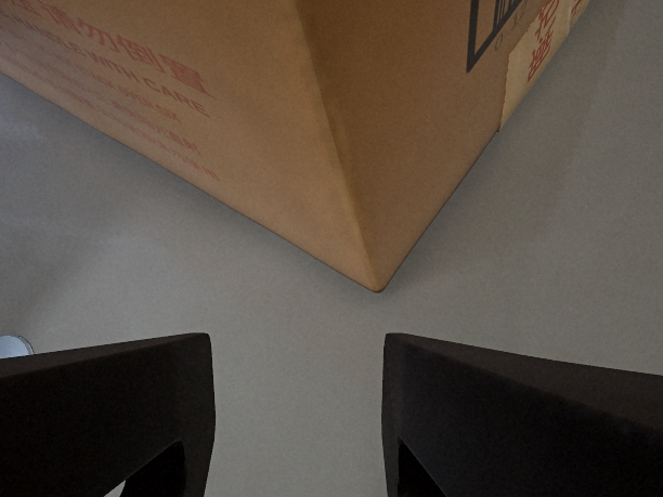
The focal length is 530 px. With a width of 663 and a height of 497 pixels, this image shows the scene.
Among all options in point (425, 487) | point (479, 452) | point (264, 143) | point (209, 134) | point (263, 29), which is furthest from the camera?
point (209, 134)

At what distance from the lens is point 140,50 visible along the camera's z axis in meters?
0.122

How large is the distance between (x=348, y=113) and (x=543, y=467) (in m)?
0.085

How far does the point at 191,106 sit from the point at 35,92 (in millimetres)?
159

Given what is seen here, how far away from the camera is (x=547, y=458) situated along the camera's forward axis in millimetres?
22

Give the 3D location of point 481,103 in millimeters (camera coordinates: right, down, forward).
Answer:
(45, -44, 161)

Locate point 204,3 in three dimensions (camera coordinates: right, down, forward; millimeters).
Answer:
(-21, -40, 87)

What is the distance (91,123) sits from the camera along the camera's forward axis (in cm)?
22.6

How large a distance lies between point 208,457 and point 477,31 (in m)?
0.115

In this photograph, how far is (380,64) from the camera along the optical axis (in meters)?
0.101

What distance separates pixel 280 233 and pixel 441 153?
62 millimetres

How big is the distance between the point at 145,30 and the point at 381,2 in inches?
2.00

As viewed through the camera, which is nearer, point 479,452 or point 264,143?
point 479,452

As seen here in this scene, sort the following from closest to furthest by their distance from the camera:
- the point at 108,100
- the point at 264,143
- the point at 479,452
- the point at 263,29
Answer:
the point at 479,452 → the point at 263,29 → the point at 264,143 → the point at 108,100

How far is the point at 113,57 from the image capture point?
13.7cm

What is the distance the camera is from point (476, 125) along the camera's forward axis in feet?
0.548

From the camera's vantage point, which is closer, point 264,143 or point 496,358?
point 496,358

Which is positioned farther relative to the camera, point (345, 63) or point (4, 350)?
point (4, 350)

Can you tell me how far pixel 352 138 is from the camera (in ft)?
0.348

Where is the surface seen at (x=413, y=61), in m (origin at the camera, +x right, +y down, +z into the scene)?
(0.017, -0.039, 0.111)

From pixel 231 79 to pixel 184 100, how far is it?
3.2cm

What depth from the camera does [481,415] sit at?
2.9 cm

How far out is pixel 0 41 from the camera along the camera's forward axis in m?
0.204
